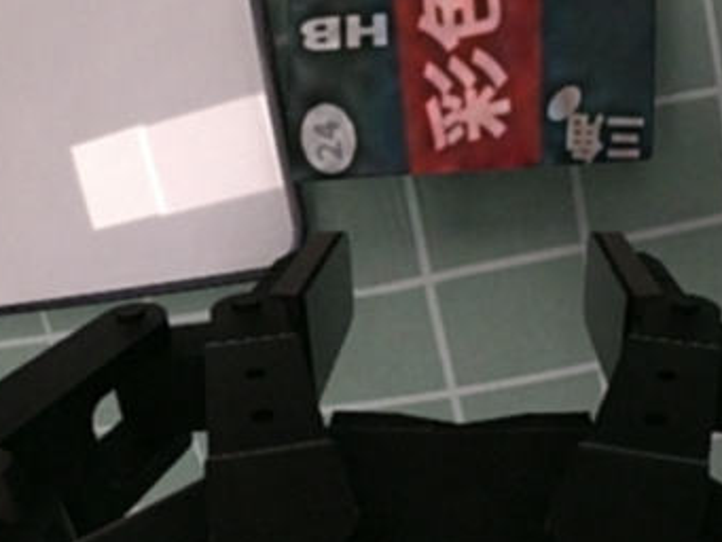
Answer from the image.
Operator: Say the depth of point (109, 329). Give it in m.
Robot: Around 0.099 meters.
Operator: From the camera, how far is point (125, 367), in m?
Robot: Around 0.093 meters.
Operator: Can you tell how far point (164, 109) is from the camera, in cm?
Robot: Around 18.2 centimeters.
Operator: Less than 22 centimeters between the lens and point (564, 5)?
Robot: Yes.
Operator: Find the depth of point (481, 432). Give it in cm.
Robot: Around 7.2 centimeters.
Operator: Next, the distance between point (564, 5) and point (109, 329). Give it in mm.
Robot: Around 124 millimeters.
